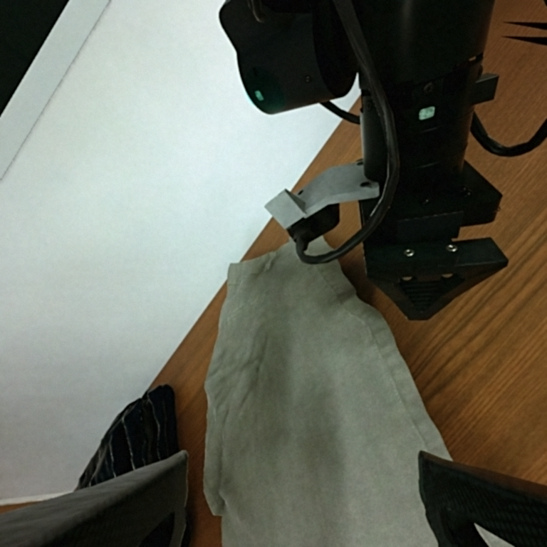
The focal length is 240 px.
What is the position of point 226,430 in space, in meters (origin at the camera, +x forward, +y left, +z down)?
(0.262, 0.052, 0.172)

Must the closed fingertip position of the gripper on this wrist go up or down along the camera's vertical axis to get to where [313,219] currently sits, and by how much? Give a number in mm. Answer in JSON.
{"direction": "up", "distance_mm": 104}

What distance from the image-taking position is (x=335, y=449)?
7.42 inches

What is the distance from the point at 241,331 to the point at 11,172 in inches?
14.54

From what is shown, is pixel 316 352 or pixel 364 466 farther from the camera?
pixel 316 352

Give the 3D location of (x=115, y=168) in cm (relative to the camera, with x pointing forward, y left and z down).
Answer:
(36.3, 24.1, -16.0)

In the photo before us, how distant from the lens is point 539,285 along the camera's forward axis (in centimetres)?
19.6

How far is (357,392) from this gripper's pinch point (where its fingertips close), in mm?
146

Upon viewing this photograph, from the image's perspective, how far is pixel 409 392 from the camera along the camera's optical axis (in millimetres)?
182

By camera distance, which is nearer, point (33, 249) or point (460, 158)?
point (460, 158)

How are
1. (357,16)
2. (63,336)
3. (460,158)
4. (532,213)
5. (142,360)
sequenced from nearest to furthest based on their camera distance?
(357,16) → (460,158) → (532,213) → (63,336) → (142,360)

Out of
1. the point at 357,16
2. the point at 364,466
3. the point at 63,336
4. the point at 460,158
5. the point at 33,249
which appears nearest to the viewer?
the point at 357,16

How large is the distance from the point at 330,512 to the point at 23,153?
0.513 m

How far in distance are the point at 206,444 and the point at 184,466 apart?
0.277 meters

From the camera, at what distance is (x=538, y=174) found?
0.229 metres

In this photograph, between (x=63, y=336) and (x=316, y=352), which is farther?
(x=63, y=336)

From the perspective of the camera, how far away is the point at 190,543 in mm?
308

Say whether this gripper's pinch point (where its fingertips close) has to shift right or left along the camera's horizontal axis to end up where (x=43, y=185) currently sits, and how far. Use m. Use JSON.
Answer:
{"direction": "left", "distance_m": 0.331}

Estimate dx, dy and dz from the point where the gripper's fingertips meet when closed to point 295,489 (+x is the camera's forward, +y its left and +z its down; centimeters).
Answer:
(12.5, -0.9, 11.7)

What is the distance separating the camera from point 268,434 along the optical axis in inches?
9.04

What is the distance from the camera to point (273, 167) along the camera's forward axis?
1.568ft

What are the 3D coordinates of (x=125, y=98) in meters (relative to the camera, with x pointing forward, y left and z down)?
(0.336, 0.208, -0.246)

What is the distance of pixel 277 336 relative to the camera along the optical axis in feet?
0.920

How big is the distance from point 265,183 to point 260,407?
1.309 feet

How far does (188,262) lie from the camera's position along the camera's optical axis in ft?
1.571

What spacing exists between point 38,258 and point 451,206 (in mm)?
512

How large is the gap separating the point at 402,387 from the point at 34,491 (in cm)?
82.7
